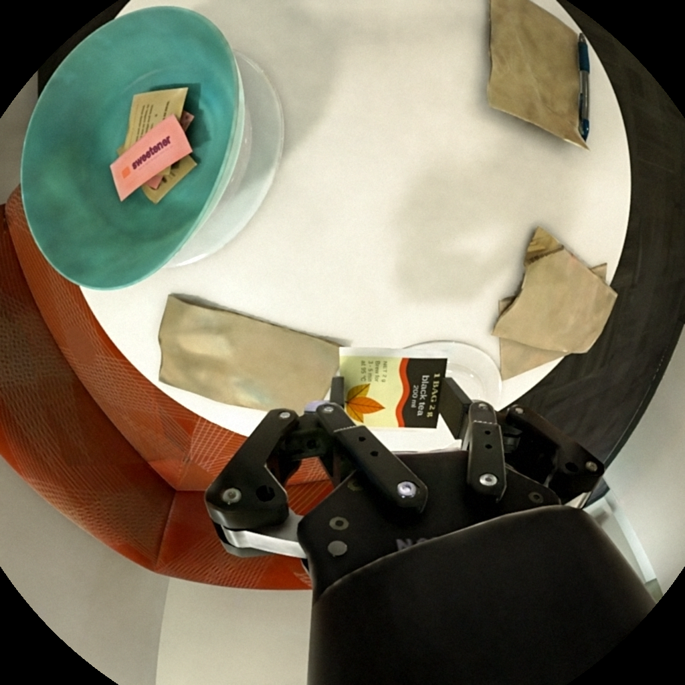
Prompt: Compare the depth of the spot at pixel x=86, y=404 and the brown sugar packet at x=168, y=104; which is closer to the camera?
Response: brown sugar packet at x=168, y=104

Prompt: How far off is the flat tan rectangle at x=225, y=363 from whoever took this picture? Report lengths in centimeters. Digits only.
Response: 23.5

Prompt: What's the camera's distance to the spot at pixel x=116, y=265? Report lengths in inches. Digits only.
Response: 5.5

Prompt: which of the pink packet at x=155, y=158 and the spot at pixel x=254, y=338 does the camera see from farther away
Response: spot at pixel x=254, y=338

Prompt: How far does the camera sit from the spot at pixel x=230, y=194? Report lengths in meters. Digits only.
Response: 0.171

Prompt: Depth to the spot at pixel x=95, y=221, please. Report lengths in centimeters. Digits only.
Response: 14.2

